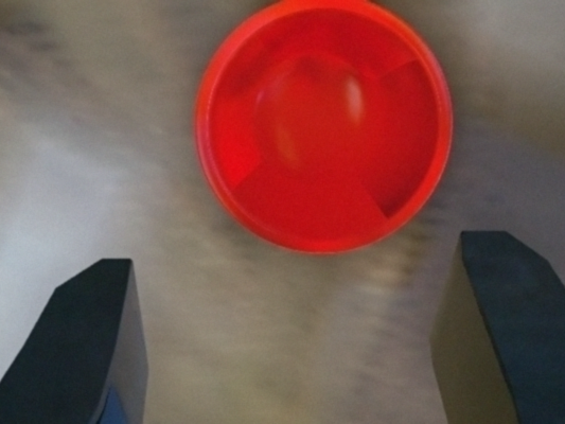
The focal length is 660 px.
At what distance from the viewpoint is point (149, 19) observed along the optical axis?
143 millimetres

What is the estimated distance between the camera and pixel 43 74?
14.5 cm

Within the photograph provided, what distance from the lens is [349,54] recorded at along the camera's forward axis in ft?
0.448

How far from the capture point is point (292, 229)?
13.1cm

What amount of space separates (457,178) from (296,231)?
0.143 feet

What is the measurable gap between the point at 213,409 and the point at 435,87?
0.306 feet

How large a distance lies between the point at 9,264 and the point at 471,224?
0.107m

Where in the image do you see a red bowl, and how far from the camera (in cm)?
[357,159], 14.4 cm

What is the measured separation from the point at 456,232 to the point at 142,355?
7.9 centimetres

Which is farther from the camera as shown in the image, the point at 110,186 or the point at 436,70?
the point at 110,186

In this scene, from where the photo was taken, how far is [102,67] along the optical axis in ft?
0.476

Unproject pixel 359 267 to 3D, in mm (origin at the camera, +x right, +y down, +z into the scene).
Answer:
(18, 13, 154)

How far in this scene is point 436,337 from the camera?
11.6 centimetres

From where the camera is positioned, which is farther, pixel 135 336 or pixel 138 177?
pixel 138 177

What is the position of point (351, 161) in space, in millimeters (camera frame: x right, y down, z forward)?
(15, -11, 145)

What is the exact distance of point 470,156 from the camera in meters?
0.149

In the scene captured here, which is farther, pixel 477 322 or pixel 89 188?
pixel 89 188

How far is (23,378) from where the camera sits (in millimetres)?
86
